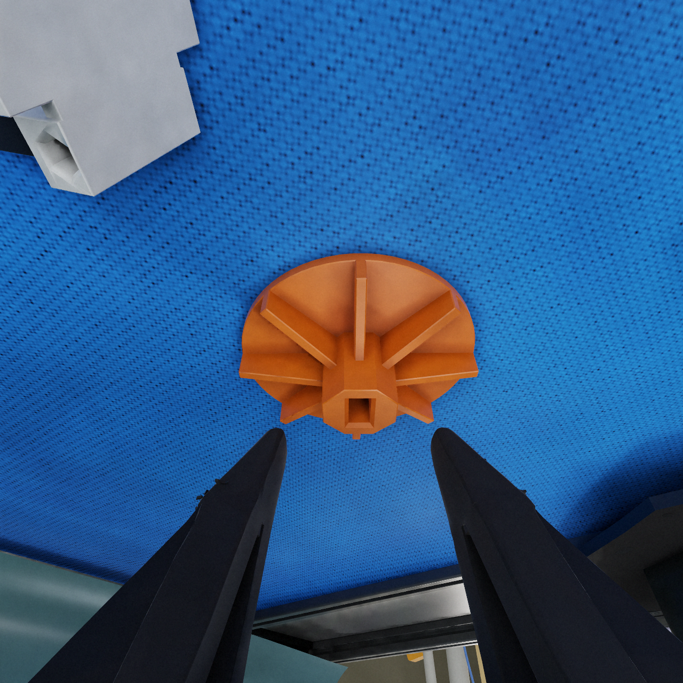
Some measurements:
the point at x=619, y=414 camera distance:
6.9 in
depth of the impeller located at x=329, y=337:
5.3 in
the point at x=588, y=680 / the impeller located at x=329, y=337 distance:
3.8 in
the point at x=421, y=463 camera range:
8.0 in
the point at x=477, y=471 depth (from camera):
4.0 in
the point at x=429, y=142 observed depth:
3.9 in
